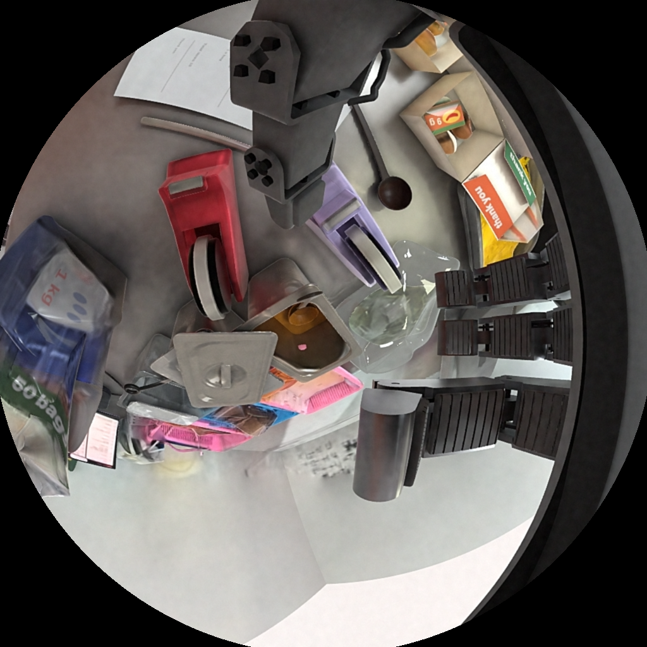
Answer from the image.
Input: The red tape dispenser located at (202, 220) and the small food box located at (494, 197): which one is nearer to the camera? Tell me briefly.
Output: The red tape dispenser.
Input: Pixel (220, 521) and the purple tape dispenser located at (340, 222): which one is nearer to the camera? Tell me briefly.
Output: The purple tape dispenser located at (340, 222).
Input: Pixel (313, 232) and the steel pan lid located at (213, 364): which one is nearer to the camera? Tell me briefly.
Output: The steel pan lid located at (213, 364).
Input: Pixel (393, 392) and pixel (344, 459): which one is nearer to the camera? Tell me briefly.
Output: Pixel (393, 392).
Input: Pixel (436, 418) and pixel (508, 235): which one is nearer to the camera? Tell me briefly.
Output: Pixel (436, 418).
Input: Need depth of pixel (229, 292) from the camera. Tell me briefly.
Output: 23.6 cm or so.
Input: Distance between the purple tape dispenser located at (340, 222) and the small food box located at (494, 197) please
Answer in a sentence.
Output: I'd say 22.9 cm.
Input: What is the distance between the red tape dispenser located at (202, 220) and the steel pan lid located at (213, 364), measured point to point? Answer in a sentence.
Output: I'd say 15.7 cm.
